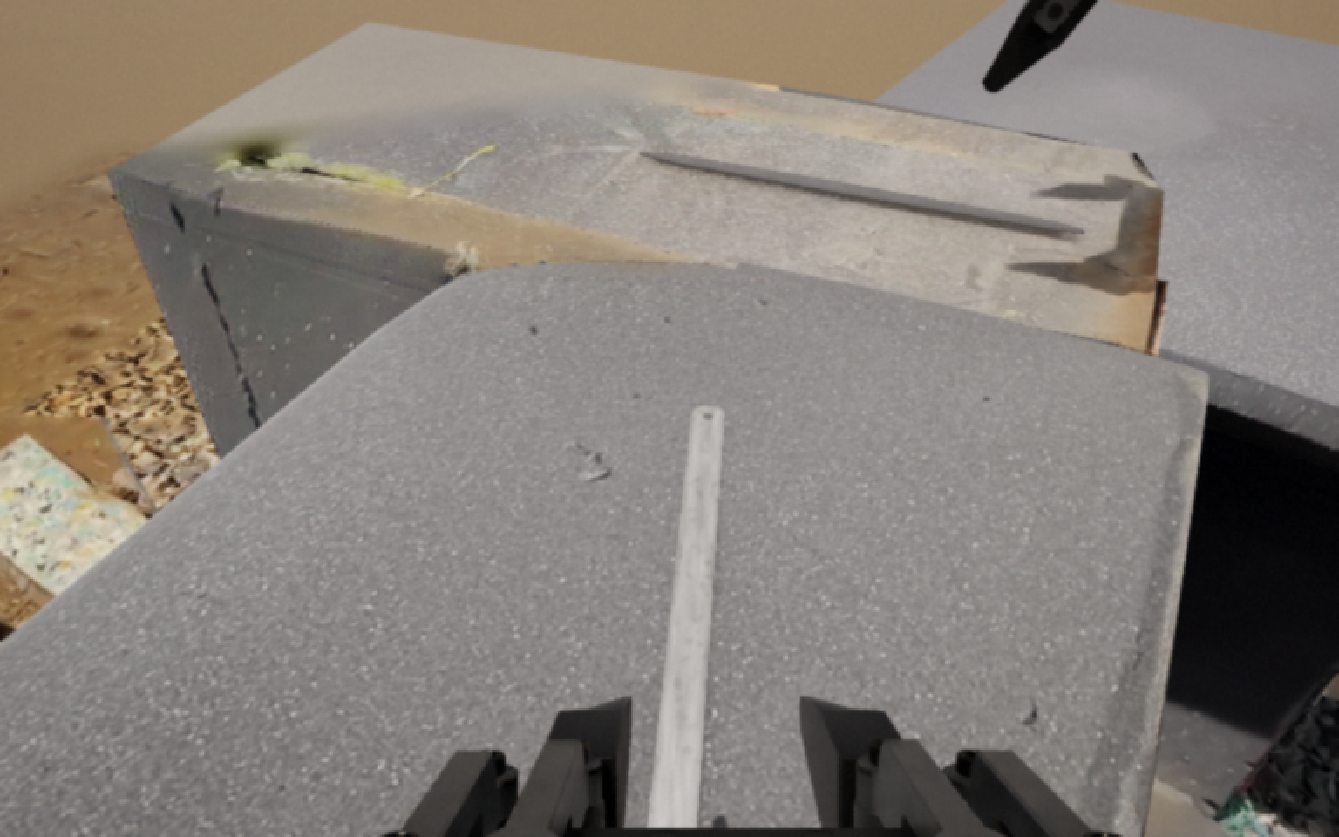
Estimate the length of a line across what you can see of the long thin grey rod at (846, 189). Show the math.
Physical size ≈ 24.8 cm
Edge pixels: (640, 153), (1084, 231)
Size in the image = √((1084 − 640)² + (231 − 153)²) = 451 px
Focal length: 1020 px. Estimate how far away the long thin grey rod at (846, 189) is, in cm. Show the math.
Depth = focal length × physical size ÷ size in the image = 1020 × 24.8 ÷ 451 = 56.1 cm
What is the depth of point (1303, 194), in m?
1.025
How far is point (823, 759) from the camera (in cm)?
18.5
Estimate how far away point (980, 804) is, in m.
0.144
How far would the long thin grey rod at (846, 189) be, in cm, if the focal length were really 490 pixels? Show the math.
Depth = focal length × physical size ÷ size in the image = 490 × 24.8 ÷ 451 = 26.9 cm
